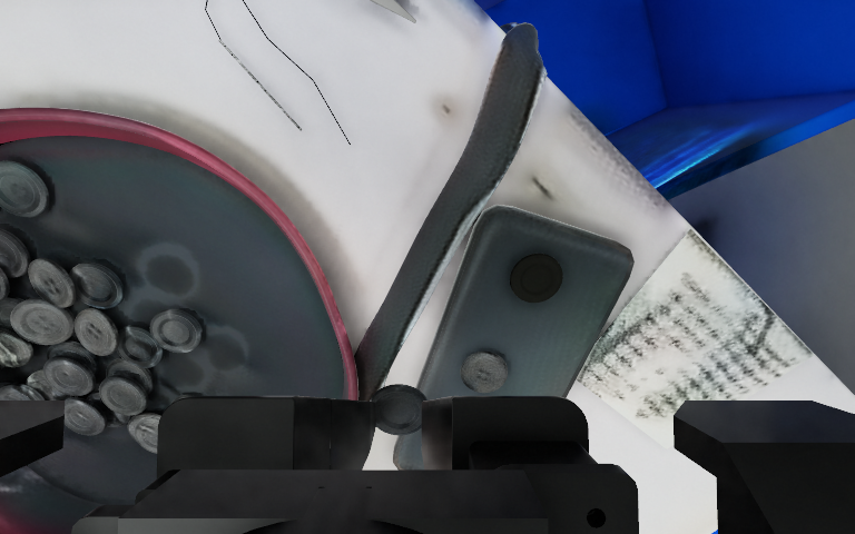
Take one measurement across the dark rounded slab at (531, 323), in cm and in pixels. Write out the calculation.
True size ~ 8.0 cm
Edge pixels: (449, 294), (593, 345)
Size in the image = sqrt((593 - 449)**2 + (345 - 294)**2) = 153 px
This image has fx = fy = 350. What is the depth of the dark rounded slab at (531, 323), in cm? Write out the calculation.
Distance from the camera = focal length * true size / size in the image = 350 * 8.0 / 153 = 18.3 cm
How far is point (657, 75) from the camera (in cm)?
80.8
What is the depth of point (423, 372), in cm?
18.9
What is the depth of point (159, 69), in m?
0.146
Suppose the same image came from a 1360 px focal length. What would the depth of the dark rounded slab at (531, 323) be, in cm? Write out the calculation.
Distance from the camera = focal length * true size / size in the image = 1360 * 8.0 / 153 = 71.1 cm
